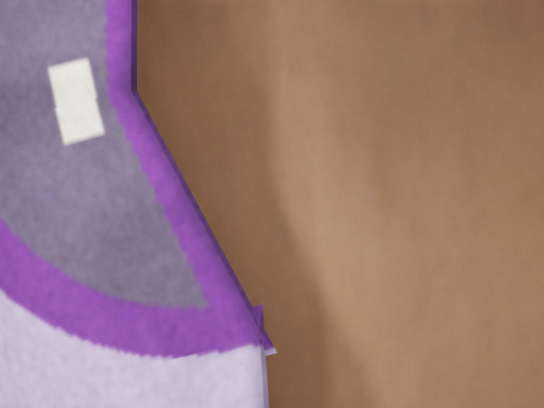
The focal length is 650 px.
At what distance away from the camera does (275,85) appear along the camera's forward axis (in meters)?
0.26

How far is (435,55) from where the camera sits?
0.26m

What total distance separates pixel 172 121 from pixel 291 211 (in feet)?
0.20

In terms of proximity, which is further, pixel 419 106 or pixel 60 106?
pixel 419 106

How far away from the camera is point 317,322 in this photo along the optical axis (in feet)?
0.83

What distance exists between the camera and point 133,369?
0.18 m

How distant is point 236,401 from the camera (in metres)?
0.17

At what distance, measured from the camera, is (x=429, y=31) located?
0.854 feet

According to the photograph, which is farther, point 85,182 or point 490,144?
point 490,144

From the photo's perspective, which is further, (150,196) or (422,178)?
(422,178)

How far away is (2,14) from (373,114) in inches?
5.52

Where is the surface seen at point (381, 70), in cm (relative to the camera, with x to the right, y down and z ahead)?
(4.4, -5.4, 26.0)

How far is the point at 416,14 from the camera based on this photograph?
261 millimetres

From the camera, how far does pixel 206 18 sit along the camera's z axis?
263mm

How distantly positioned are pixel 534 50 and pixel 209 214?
0.15 meters

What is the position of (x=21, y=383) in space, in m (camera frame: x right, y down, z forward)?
(-0.068, 0.049, 0.176)

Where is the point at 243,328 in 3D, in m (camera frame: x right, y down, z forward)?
(-0.008, 0.034, 0.176)

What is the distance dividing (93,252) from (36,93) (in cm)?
4.8

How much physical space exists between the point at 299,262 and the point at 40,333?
108mm

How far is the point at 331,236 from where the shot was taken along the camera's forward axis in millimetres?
255

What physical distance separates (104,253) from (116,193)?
1.7cm
